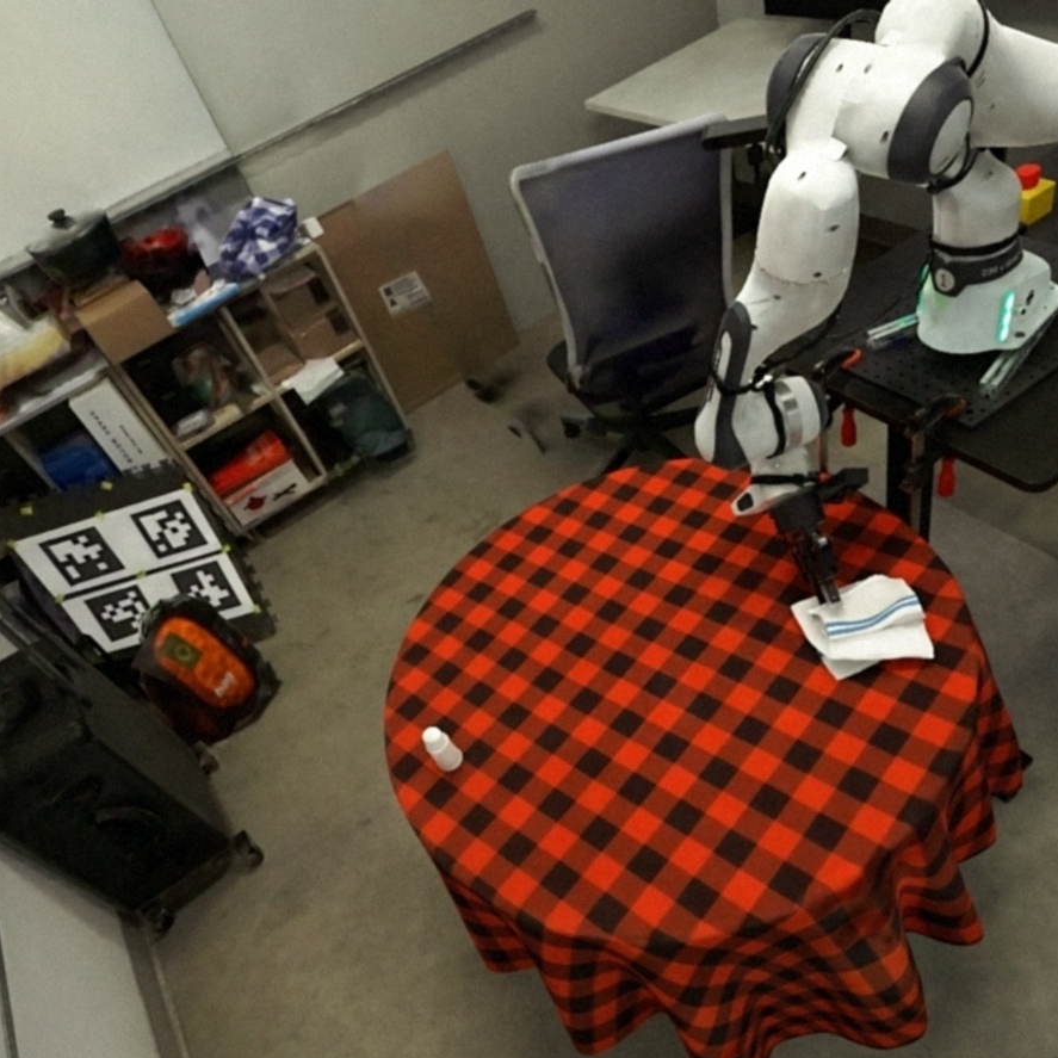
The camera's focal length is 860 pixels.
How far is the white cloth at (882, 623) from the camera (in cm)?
118.2
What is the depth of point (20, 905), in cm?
170.7
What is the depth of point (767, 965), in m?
1.147
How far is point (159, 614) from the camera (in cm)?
235.5
